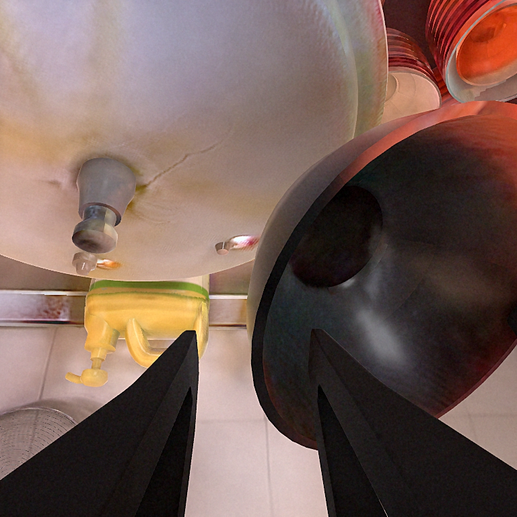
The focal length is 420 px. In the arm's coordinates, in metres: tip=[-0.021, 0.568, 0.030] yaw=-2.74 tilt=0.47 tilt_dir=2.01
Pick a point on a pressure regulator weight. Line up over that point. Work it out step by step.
Pressure regulator weight: at (107, 188)
Going straight down, the gripper lands at: (251, 275)
Offset right in the image ≈ -0.068 m
Offset up in the image ≈ -0.043 m, after correcting for the viewing angle (in raw pixels, the point is above the landing spot)
Image right, in the arm's axes = (cos(yaw), sin(yaw)) = (cos(-2.74), sin(-2.74)) = (-0.920, -0.391)
Image up, in the arm's axes = (-sin(yaw), cos(yaw)) = (0.391, -0.920)
Move = offset right × image right + offset up × image up = -0.068 × (-0.920, -0.391) + (-0.043) × (0.391, -0.920) = (0.046, 0.066) m
New position = tip + move = (-0.021, 0.568) + (0.046, 0.066) = (0.025, 0.634) m
Distance to move = √(0.046² + 0.066²) = 0.080 m
Lined up before moving (within 0.02 m)? 0.080 ≥ 0.02, so no
